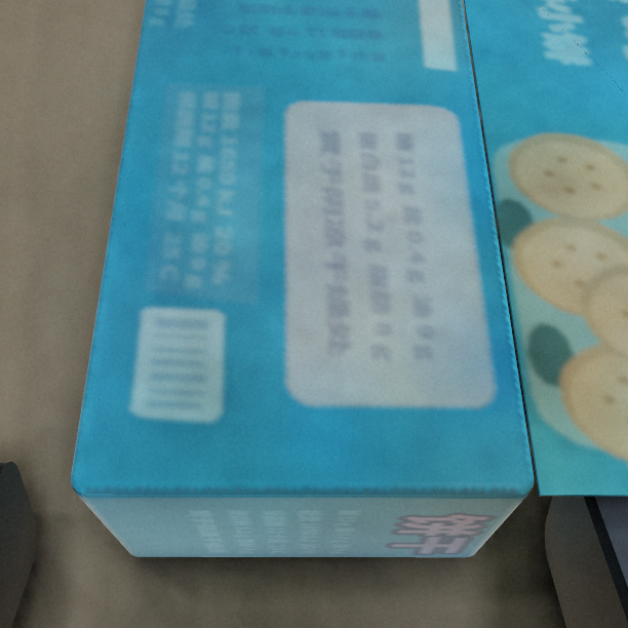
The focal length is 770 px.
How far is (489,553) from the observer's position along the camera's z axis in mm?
132

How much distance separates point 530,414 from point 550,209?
0.035 m

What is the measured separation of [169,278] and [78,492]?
0.033 metres

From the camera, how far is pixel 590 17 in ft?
0.463

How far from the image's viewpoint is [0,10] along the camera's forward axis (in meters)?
0.197

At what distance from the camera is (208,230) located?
0.384 feet

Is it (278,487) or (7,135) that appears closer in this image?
(278,487)

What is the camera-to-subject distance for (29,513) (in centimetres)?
12.6

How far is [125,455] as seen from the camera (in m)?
0.100

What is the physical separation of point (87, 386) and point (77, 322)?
52mm

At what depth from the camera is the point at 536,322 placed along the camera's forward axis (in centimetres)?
11.0

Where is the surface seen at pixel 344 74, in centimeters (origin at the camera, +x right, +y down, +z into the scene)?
(0.5, -4.1, 13.3)

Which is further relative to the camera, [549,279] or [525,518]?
[525,518]

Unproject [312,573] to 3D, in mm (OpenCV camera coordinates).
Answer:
(0, 44, 130)

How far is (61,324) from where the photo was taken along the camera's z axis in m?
0.153

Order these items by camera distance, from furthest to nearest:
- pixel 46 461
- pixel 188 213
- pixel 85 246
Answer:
pixel 85 246 → pixel 46 461 → pixel 188 213

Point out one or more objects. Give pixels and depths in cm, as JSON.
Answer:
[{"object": "blue food package", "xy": [290, 120], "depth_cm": 12.8}]

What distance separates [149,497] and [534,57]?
9.8cm
